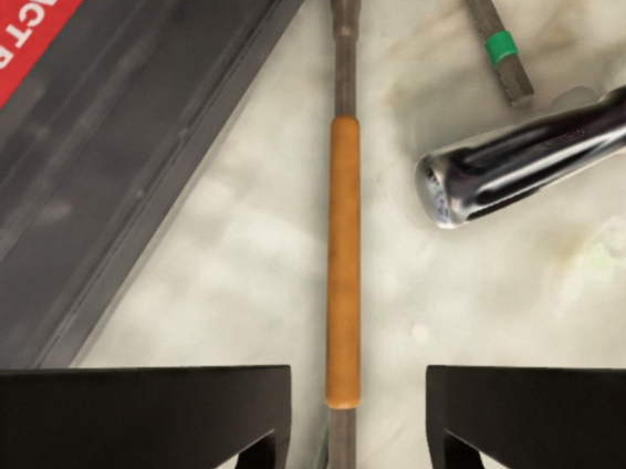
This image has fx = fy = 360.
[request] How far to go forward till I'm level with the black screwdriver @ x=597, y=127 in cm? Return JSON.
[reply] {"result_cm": 4.4}
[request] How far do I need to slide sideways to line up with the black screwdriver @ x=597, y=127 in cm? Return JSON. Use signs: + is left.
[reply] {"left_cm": -7.8}
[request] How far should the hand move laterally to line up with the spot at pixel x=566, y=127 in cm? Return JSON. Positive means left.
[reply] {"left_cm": -6.8}
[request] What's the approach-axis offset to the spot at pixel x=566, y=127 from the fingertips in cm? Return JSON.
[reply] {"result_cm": 4.4}
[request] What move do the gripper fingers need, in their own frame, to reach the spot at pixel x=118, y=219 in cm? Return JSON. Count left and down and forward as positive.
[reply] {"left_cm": 7.2, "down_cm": -3.7, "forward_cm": 3.6}
